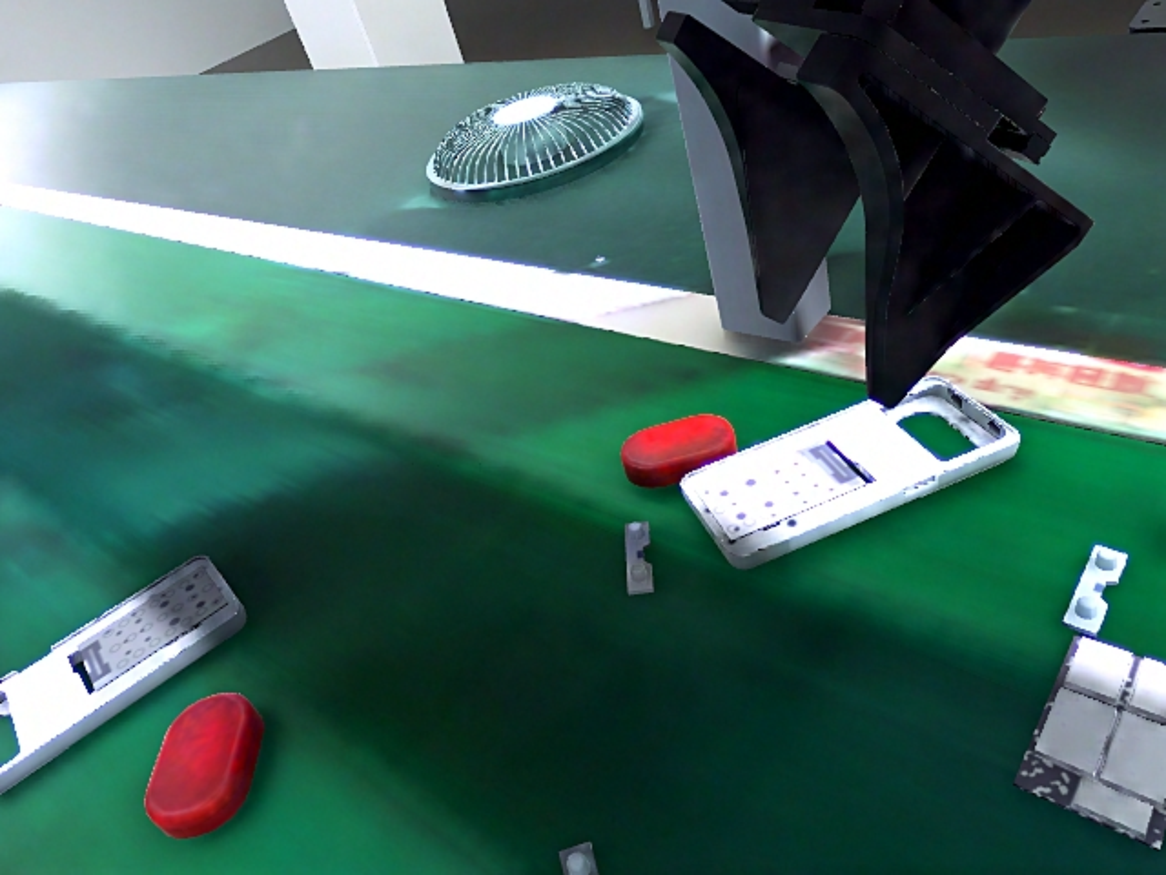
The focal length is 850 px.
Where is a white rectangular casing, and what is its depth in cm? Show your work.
Location: (869, 438)
Endpoints: (705, 526), (987, 409)
Span in pixels = sqrt((987 - 705)**2 + (526 - 409)**2) = 305 px
Physical span ~ 14.0 cm
Depth = focal length * physical span / span in pixels = 850 * 14.0 / 305 = 39.0 cm
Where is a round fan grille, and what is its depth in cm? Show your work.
Location: (518, 133)
Endpoints: (428, 177), (641, 106)
Span in pixels = sqrt((641 - 428)**2 + (177 - 106)**2) = 225 px
Physical span ~ 21.0 cm
Depth = focal length * physical span / span in pixels = 850 * 21.0 / 225 = 79.3 cm
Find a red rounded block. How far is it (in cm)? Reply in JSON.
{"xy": [203, 744], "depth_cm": 32.8}
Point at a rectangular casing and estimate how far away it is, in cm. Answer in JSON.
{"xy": [51, 717], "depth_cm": 36.5}
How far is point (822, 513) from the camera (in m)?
0.35
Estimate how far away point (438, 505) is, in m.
0.43
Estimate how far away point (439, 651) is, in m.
0.36
